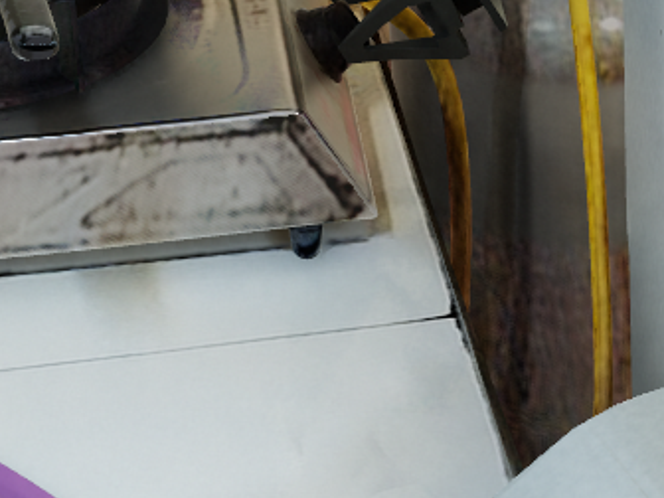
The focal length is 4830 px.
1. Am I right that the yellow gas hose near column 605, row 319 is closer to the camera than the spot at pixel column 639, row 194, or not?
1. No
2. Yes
1
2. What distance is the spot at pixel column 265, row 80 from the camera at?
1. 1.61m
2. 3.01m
2
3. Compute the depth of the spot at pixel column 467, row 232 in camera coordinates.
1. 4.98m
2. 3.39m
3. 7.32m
2
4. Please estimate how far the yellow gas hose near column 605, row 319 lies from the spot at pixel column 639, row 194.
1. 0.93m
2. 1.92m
1
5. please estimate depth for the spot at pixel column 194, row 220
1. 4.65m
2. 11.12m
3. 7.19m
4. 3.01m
4
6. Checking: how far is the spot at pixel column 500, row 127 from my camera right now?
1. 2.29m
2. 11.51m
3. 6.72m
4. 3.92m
4
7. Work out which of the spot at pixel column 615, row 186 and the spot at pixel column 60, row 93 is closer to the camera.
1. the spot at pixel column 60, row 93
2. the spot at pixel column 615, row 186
1
